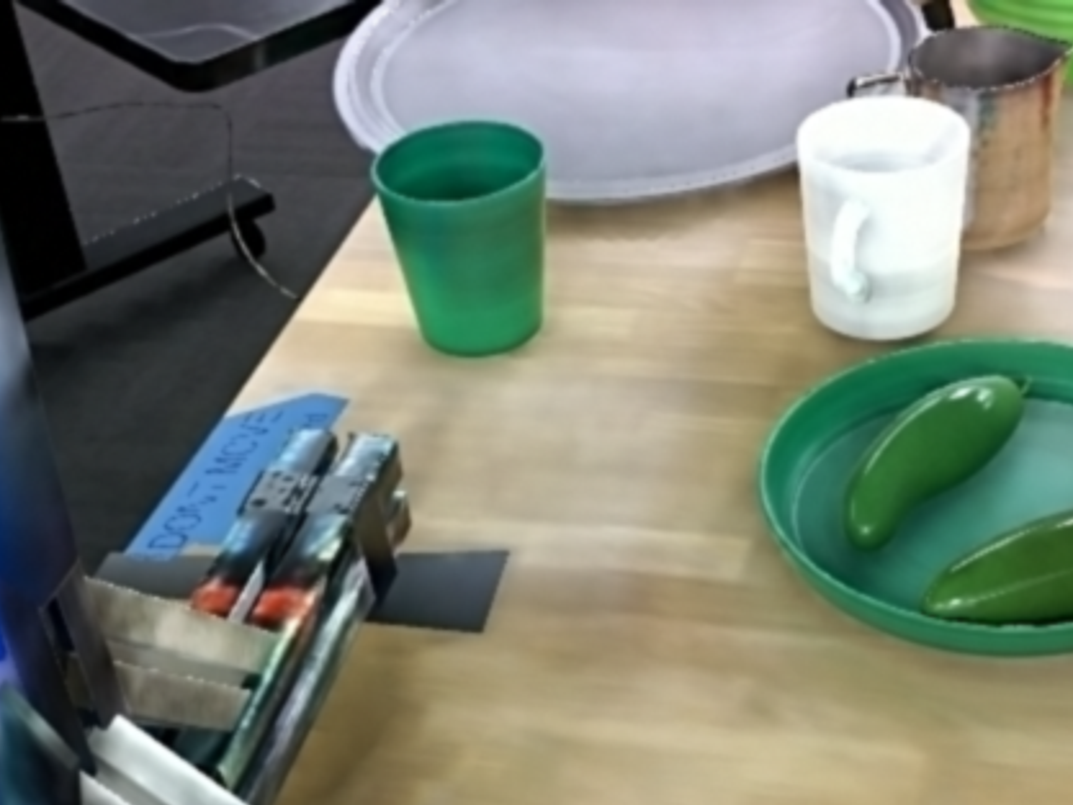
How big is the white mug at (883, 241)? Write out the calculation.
Actual size ≈ 10.6 cm
Endpoints: (883, 95), (883, 338)
Size in the image = 338 - 95 = 243 px
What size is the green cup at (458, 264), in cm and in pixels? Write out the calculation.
Actual size ≈ 10.4 cm
Endpoints: (458, 121), (458, 357)
Size in the image = 357 - 121 = 236 px
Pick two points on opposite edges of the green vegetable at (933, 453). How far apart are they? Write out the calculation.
Actual size ≈ 3.6 cm
Endpoints: (902, 414), (959, 485)
Size in the image = √((959 - 902)² + (485 - 414)²) = 91 px
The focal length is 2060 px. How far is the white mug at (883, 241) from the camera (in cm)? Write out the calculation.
Distance from the camera = focal length · actual size / size in the image = 2060 · 10.6 / 243 = 89.9 cm
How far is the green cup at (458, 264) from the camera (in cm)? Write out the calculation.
Distance from the camera = focal length · actual size / size in the image = 2060 · 10.4 / 236 = 90.8 cm
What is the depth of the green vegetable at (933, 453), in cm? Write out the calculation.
Distance from the camera = focal length · actual size / size in the image = 2060 · 3.6 / 91 = 81.5 cm
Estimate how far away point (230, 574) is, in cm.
73.5
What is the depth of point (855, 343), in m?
0.901
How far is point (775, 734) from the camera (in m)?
0.714
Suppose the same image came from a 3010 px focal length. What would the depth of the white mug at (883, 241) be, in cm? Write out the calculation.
Distance from the camera = focal length · actual size / size in the image = 3010 · 10.6 / 243 = 131.3 cm
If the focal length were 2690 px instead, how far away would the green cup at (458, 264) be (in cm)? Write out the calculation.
Distance from the camera = focal length · actual size / size in the image = 2690 · 10.4 / 236 = 118.5 cm
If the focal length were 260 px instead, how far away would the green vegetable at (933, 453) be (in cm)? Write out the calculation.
Distance from the camera = focal length · actual size / size in the image = 260 · 3.6 / 91 = 10.3 cm
